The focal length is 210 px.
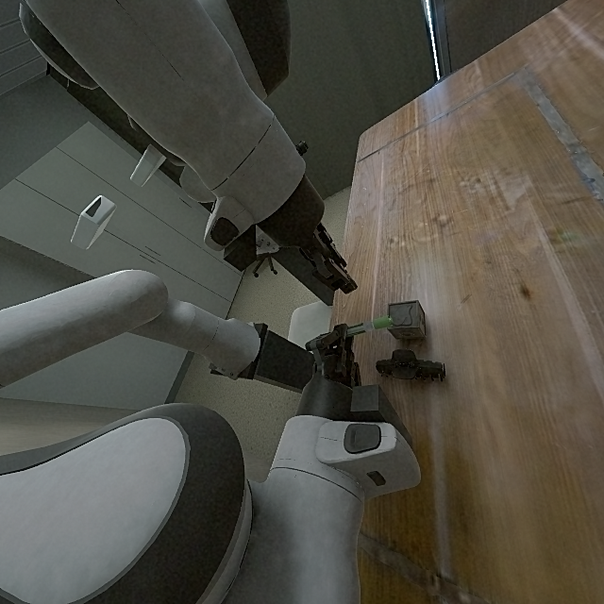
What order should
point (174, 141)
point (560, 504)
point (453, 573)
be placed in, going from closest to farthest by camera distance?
point (174, 141)
point (560, 504)
point (453, 573)

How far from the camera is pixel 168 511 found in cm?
9.2

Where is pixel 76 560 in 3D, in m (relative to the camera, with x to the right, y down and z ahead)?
(-0.084, 0.097, 0.079)

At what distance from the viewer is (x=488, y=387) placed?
0.307 m

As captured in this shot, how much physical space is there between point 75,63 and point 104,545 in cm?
64.5

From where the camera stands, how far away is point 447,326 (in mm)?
376

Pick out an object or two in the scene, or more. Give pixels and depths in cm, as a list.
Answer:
- dark gray block (411, 318): 36.8 cm

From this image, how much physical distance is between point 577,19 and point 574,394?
915 millimetres

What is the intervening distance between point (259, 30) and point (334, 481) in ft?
1.259

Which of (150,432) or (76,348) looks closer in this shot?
(150,432)

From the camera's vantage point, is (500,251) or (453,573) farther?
(500,251)

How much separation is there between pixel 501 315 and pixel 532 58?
0.740 metres

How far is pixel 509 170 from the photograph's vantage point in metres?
0.443

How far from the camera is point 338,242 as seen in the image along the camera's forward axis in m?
2.040

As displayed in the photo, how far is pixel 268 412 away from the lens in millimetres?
1586

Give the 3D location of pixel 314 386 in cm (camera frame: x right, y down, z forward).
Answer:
(1.5, 9.8, 24.5)

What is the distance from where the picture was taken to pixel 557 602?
0.678ft

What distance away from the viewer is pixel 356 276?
1.836ft
